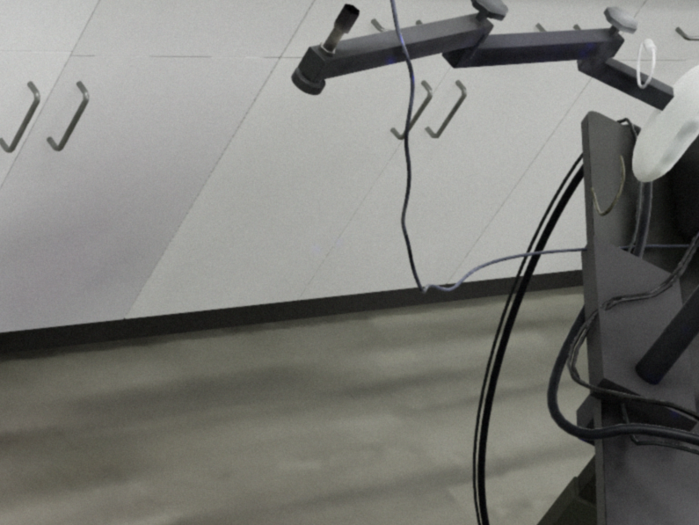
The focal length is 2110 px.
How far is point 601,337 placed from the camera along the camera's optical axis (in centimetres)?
231.2

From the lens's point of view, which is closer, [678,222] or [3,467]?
[678,222]

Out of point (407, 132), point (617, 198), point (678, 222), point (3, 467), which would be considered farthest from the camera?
point (3, 467)

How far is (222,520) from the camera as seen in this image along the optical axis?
3.35 metres

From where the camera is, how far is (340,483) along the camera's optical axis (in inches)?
140.40

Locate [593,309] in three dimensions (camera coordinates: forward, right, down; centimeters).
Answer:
(237.3, 27.4, 5.2)

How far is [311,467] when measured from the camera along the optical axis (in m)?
3.56

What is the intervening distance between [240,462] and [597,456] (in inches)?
53.49

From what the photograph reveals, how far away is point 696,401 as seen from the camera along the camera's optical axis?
2356 millimetres

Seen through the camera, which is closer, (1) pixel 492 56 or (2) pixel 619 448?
(1) pixel 492 56

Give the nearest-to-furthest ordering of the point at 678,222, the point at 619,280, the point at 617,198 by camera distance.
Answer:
the point at 617,198 < the point at 619,280 < the point at 678,222

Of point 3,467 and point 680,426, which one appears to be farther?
point 3,467

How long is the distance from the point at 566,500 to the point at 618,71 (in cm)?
108.2

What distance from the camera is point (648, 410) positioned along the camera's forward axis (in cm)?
227.0

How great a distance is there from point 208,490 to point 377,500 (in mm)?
340

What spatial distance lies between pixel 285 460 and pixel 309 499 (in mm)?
86

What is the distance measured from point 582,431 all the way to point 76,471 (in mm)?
1251

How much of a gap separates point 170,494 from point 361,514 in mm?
369

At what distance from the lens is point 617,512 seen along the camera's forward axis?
211.9 centimetres

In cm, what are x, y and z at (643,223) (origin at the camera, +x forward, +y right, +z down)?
(258.4, 36.0, -4.7)

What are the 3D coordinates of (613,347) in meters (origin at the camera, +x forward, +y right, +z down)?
(2.307, 0.289, 0.093)

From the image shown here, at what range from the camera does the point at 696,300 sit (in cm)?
223.0

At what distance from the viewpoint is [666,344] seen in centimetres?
226.1
